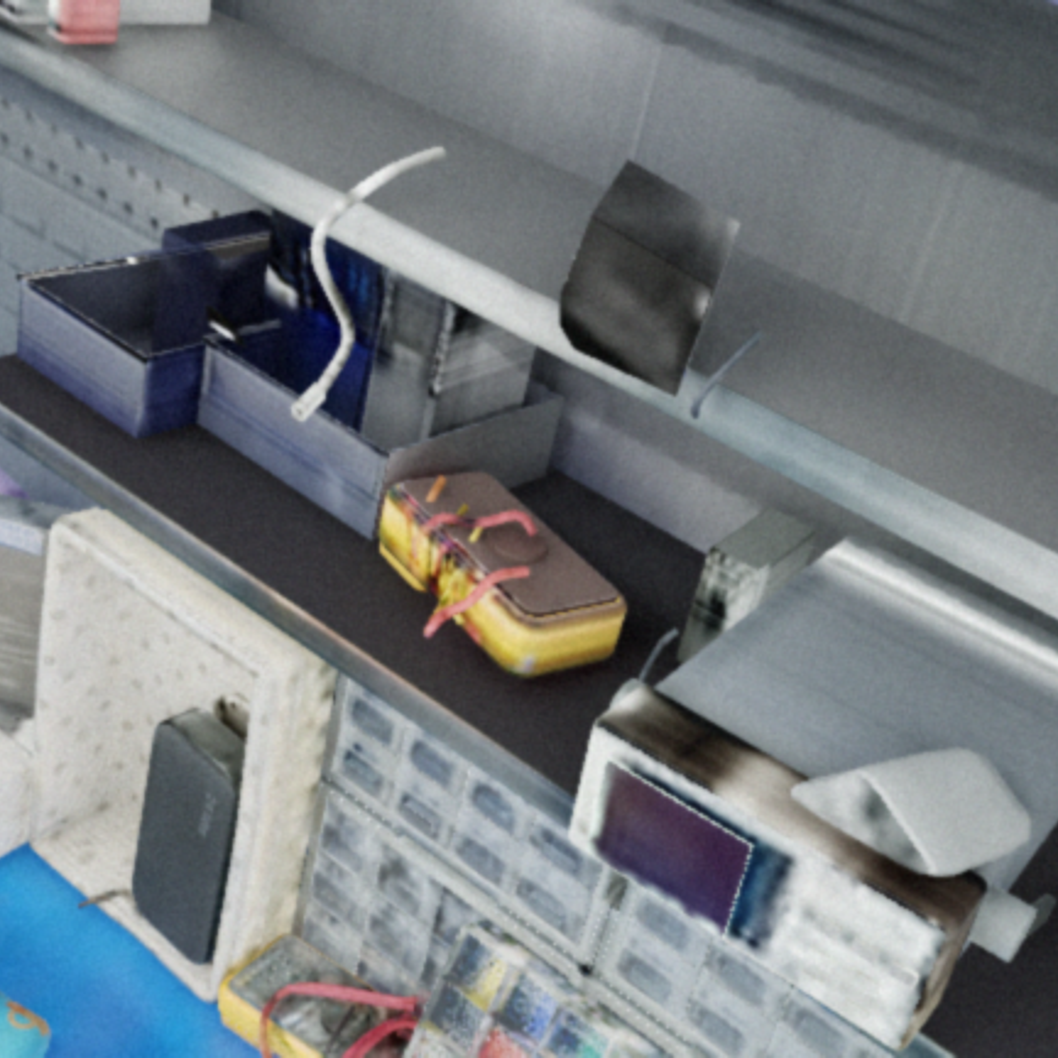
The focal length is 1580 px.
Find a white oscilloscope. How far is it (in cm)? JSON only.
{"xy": [677, 829], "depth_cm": 81.0}
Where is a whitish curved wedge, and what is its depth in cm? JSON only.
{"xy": [922, 804], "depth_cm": 77.2}
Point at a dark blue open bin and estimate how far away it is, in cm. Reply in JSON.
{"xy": [108, 319], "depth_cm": 126.0}
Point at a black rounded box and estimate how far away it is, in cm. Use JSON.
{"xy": [206, 745], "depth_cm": 121.3}
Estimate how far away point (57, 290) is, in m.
1.206
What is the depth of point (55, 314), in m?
1.163
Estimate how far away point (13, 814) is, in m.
1.363
